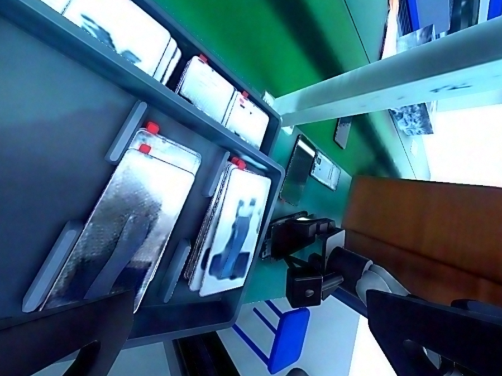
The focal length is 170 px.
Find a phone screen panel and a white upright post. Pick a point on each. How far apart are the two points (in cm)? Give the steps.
Phone screen panel: pixel (128, 226), depth ≈ 16.4 cm
White upright post: pixel (431, 70), depth ≈ 16.1 cm
Difference across the image ≈ 33.3 cm
Depth difference = 16.4 − 16.1 = 0.3 cm
Total distance = √(difference across the image² + depth difference²) = √(33.3² + 0.3²) = 33.3 cm
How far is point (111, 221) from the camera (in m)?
0.16
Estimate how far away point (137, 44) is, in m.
0.17
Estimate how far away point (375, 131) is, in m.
0.74
